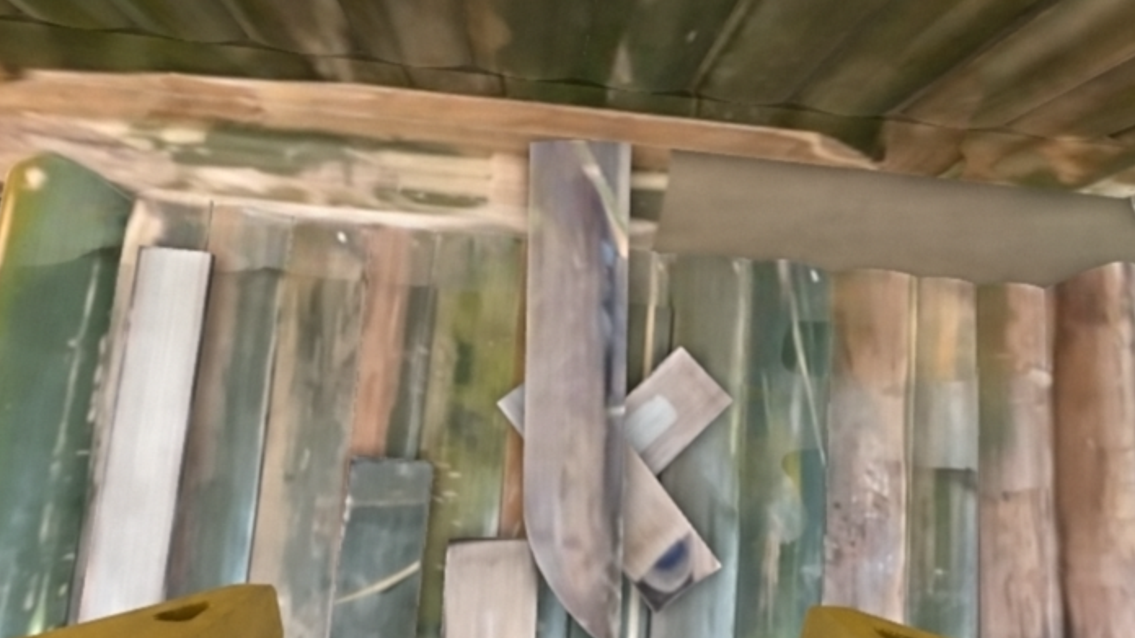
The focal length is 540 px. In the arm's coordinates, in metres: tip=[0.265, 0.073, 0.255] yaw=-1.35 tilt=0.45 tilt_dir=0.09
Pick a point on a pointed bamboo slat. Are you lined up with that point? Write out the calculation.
Pointed bamboo slat: pixel (596, 379)
Where the gripper would land: (513, 460)
Error right in the image ≈ 0.043 m
Error up in the image ≈ 0.049 m
Image right, in the arm's axes = (cos(yaw), sin(yaw)) = (cos(-1.35), sin(-1.35)) = (0.219, -0.976)
Image up, in the arm's axes = (-sin(yaw), cos(yaw)) = (0.976, 0.219)
Move = error right × image right + error up × image up = 0.043 × (0.219, -0.976) + 0.049 × (0.976, 0.219) = (0.057, -0.031) m
Target = tip + move = (0.265, 0.073) + (0.057, -0.031) = (0.322, 0.042) m
Distance to move = √(0.057² + (-0.031)²) = 0.065 m
Lined up (within 0.02 m)? 0.065 ≥ 0.02, so no
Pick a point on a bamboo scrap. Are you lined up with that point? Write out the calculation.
Bamboo scrap: pixel (357, 632)
Where the gripper would land: (513, 460)
Error right in the image ≈ -0.083 m
Error up in the image ≈ -0.095 m
Image right, in the arm's axes = (cos(yaw), sin(yaw)) = (cos(-1.35), sin(-1.35)) = (0.219, -0.976)
Image up, in the arm's axes = (-sin(yaw), cos(yaw)) = (0.976, 0.219)
Move = error right × image right + error up × image up = -0.083 × (0.219, -0.976) + (-0.095) × (0.976, 0.219) = (-0.111, 0.060) m
Target = tip + move = (0.265, 0.073) + (-0.111, 0.060) = (0.154, 0.133) m
Distance to move = √((-0.111)² + 0.060²) = 0.126 m
Lined up (within 0.02 m)? 0.126 ≥ 0.02, so no
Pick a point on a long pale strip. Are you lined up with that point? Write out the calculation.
Long pale strip: pixel (158, 284)
Where the gripper would land: (513, 460)
Error right in the image ≈ -0.208 m
Error up in the image ≈ 0.096 m
Image right, in the arm's axes = (cos(yaw), sin(yaw)) = (cos(-1.35), sin(-1.35)) = (0.219, -0.976)
Image up, in the arm's axes = (-sin(yaw), cos(yaw)) = (0.976, 0.219)
Move = error right × image right + error up × image up = -0.208 × (0.219, -0.976) + 0.096 × (0.976, 0.219) = (0.048, 0.224) m
Target = tip + move = (0.265, 0.073) + (0.048, 0.224) = (0.313, 0.297) m
Distance to move = √(0.048² + 0.224²) = 0.229 m
Lined up (within 0.02 m)? 0.229 ≥ 0.02, so no
